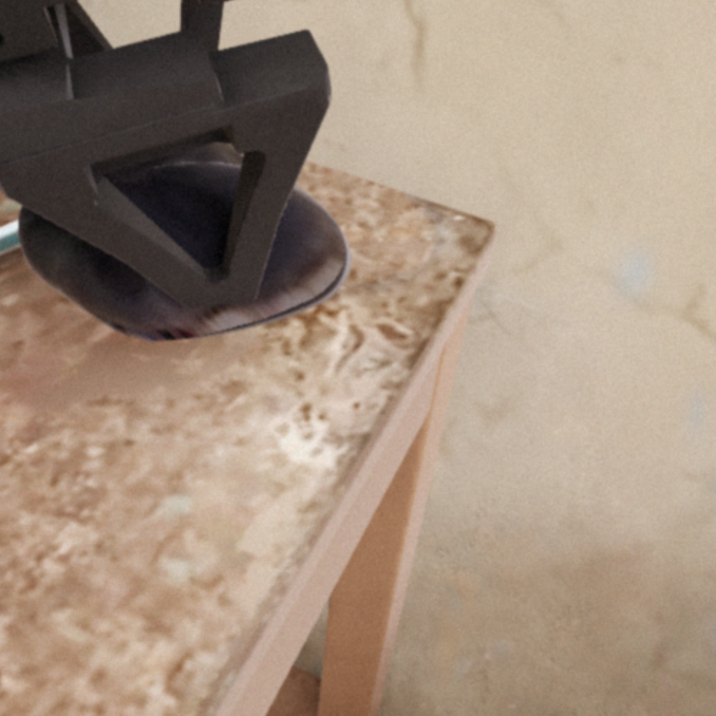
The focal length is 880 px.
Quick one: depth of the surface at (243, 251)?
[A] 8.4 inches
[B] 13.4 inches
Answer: [A]
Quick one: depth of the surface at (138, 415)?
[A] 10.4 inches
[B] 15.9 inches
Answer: [A]
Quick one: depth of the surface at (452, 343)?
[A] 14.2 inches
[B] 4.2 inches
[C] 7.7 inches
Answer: [A]
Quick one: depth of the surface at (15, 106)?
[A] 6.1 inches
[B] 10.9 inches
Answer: [A]
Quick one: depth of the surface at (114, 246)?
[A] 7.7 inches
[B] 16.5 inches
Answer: [A]
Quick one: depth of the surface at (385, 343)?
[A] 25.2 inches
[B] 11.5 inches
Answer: [B]
